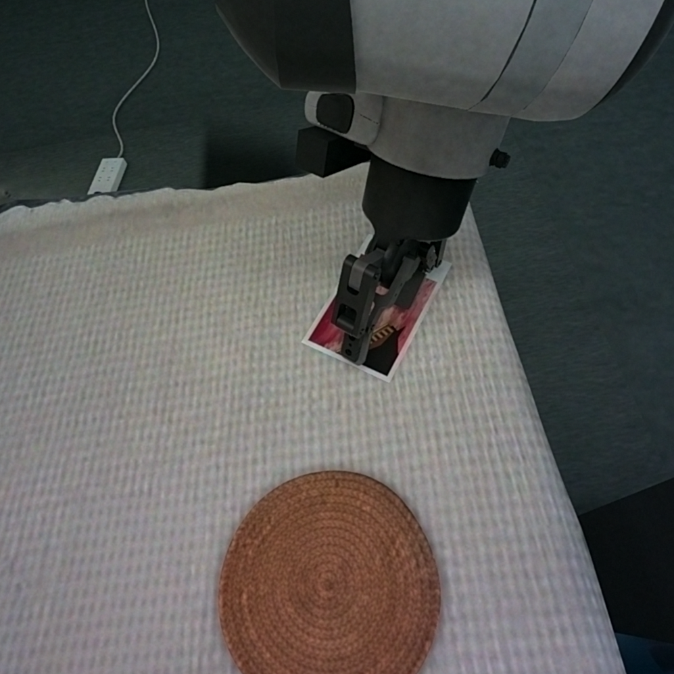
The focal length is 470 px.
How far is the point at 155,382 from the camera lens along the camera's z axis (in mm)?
435

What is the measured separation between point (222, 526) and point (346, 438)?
0.12m

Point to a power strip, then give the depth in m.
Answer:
[110, 182], 1.603 m

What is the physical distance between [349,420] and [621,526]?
379mm

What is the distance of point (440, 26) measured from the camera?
6.40 inches

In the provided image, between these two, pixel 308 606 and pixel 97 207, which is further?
pixel 97 207

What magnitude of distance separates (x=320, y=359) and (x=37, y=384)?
0.27 metres

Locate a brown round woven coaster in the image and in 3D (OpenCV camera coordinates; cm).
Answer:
[368,581], at (2.2, 17.4, 33.3)

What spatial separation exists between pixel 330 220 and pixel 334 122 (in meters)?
0.19

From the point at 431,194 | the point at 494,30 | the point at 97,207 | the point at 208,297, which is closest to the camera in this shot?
the point at 494,30

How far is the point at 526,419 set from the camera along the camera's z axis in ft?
1.25

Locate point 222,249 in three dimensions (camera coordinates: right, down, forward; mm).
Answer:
(-123, -93, 502)

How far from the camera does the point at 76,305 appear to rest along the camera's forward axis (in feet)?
1.60

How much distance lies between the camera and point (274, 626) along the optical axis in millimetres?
326

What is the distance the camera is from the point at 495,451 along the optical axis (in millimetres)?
373

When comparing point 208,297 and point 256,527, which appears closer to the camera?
point 256,527

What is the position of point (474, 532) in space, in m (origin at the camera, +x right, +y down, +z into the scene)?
(0.102, 0.145, 0.347)

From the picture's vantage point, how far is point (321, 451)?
388 millimetres

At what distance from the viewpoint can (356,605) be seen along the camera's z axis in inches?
12.87
